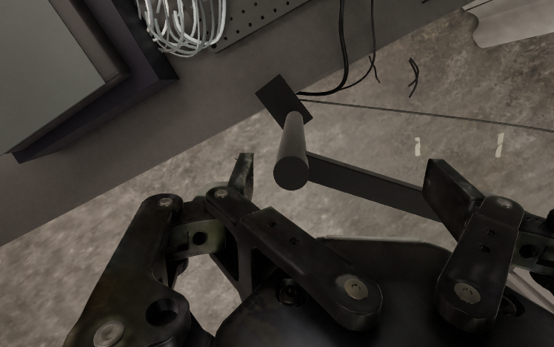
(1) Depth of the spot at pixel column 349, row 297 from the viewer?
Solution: 7.0 cm
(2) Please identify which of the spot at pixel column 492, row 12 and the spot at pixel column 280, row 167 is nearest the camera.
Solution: the spot at pixel column 280, row 167
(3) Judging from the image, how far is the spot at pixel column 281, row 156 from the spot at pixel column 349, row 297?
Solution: 21.8 cm
